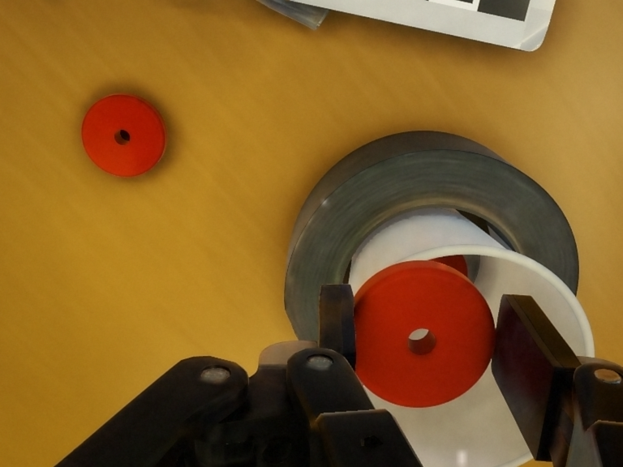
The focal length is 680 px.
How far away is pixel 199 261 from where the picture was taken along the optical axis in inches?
13.03

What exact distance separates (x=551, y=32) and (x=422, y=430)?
0.587 ft

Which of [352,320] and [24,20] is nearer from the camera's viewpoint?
[352,320]

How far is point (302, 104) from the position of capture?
306mm

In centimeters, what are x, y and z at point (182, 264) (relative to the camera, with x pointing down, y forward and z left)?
(1.5, 33.1, 6.3)

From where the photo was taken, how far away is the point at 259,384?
0.407 feet

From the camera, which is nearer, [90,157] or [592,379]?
[592,379]

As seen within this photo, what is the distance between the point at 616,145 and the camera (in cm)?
31.3

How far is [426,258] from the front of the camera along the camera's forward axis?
0.701ft

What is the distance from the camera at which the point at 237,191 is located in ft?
1.05

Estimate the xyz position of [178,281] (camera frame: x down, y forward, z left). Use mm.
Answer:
(24, 334, 66)

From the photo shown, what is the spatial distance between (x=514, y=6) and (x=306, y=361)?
0.21 metres

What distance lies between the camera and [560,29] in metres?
0.30

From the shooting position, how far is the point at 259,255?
330mm

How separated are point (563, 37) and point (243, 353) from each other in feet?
0.70

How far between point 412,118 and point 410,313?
0.534 ft

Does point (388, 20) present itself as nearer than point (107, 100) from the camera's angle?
Yes

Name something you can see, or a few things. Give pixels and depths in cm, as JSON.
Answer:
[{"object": "red token", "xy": [384, 339], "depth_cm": 16.6}, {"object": "black tape roll", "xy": [466, 180], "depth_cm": 27.1}]
